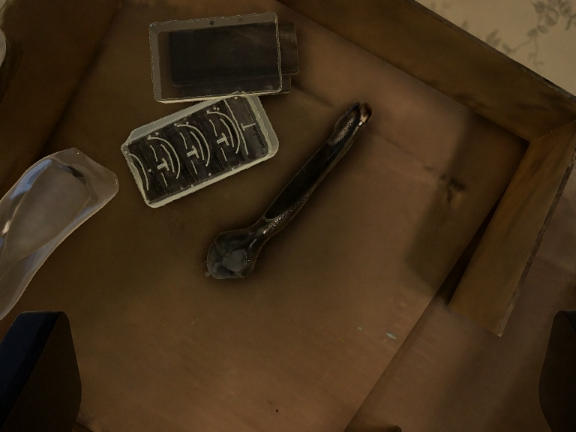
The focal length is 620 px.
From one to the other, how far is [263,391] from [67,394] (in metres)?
0.268

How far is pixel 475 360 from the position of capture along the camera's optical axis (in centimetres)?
35.1

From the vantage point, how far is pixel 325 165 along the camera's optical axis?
1.134 ft

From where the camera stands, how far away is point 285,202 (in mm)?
347

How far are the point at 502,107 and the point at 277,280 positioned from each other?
15.5 cm

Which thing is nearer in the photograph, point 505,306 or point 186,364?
point 505,306

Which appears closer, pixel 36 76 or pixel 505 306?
pixel 505 306

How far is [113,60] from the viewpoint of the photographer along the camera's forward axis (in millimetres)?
363

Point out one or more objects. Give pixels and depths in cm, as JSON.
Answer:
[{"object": "razor", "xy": [225, 255], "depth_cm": 35.0}]

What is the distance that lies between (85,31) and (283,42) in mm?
108

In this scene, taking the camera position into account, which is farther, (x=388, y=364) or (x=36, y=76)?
(x=388, y=364)

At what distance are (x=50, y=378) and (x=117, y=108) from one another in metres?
0.284

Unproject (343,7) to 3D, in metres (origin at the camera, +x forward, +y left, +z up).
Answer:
(0.310, -0.028, 0.104)

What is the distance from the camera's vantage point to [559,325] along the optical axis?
0.353 feet

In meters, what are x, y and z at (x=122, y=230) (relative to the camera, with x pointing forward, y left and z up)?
(0.366, 0.097, -0.009)

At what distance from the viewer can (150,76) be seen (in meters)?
0.362

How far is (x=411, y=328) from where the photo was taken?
1.177 ft

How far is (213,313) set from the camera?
1.199 ft
